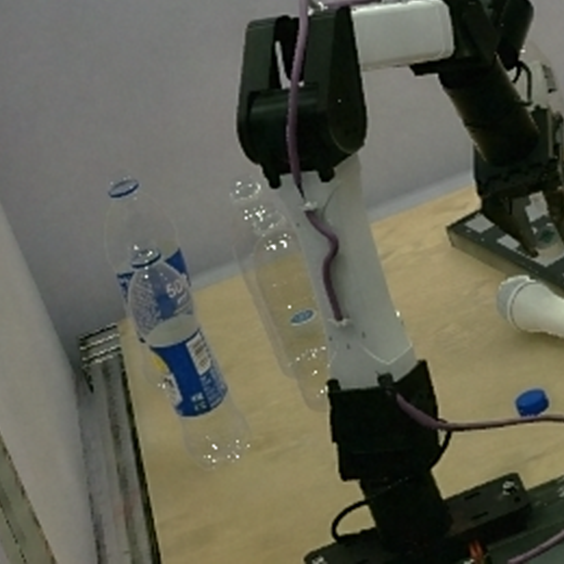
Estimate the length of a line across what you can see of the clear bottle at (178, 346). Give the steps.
Actual span: about 22.7 cm
Edge pixels: (133, 243), (228, 461)
Span in the image = sqrt((228 - 133)^2 + (461 - 243)^2) = 238 px
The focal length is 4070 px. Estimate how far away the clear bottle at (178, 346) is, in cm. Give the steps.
Distance = focal length * actual span / span in the image = 4070 * 22.7 / 238 = 388.2 cm
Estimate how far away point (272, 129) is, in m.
3.38
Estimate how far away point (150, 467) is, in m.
3.83
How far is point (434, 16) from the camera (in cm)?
355.0
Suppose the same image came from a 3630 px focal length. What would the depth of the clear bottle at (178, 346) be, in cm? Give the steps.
Distance = focal length * actual span / span in the image = 3630 * 22.7 / 238 = 346.2 cm
